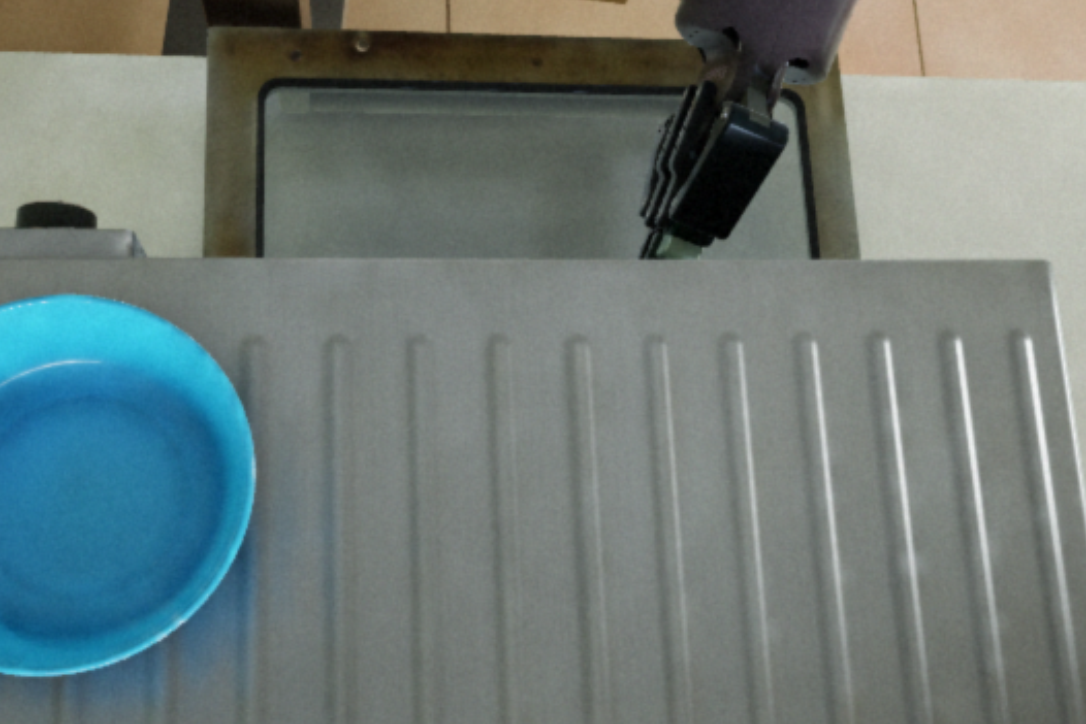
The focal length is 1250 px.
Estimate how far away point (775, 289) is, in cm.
47.1
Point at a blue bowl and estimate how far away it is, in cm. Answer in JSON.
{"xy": [7, 448], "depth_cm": 41.0}
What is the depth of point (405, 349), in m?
0.444
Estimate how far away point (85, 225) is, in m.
0.469
